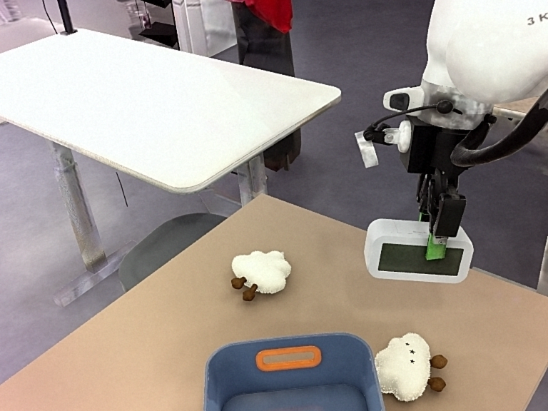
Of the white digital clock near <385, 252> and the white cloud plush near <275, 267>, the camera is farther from the white cloud plush.
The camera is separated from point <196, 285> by 100 cm.
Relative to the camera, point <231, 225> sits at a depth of 113 cm.
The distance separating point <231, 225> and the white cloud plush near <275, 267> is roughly 20 cm.
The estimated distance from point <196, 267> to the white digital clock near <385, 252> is 37 cm.
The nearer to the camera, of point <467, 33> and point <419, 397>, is point <467, 33>.
